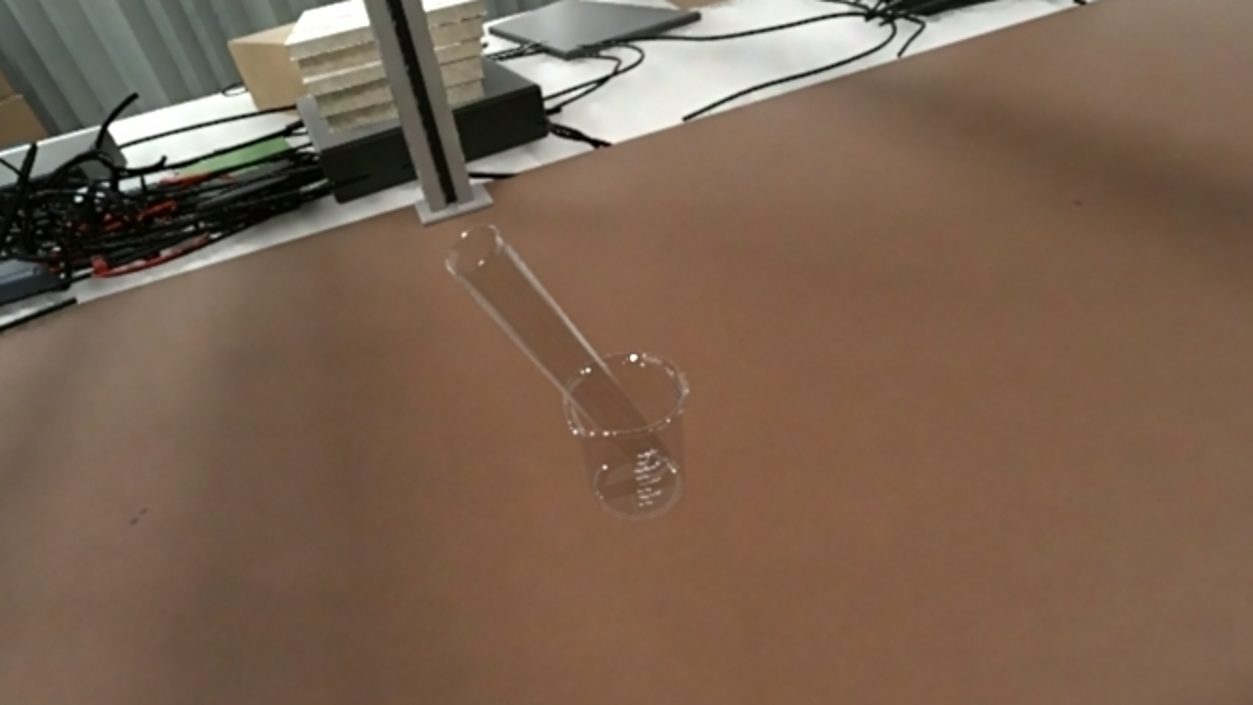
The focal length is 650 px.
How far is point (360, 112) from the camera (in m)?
0.616
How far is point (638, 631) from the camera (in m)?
0.243
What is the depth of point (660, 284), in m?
0.419
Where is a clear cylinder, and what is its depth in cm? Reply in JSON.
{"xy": [515, 291], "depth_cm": 19.3}
